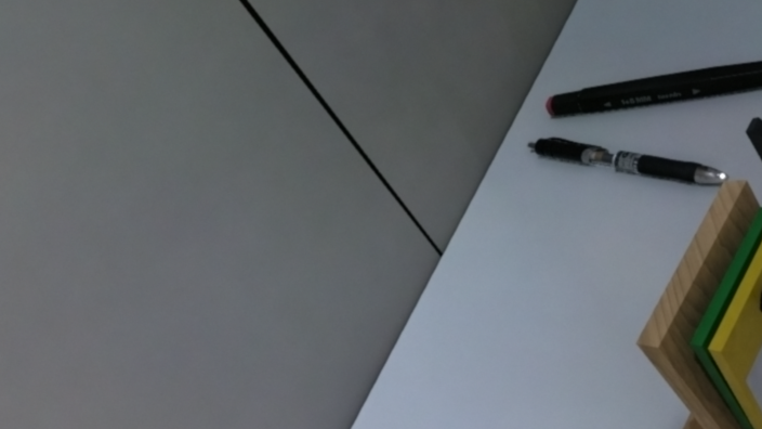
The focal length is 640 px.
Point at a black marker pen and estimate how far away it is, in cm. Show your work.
Location: (609, 92)
Opposite edges: (578, 102), (711, 81)
Size in pixels = √((711 - 578)² + (102 - 81)²) = 135 px
Physical size ≈ 9.0 cm
Depth = focal length · physical size / size in pixels = 640 · 9.0 / 135 = 42.7 cm
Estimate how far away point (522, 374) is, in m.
0.349
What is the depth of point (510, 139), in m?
0.487
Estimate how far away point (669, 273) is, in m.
0.343
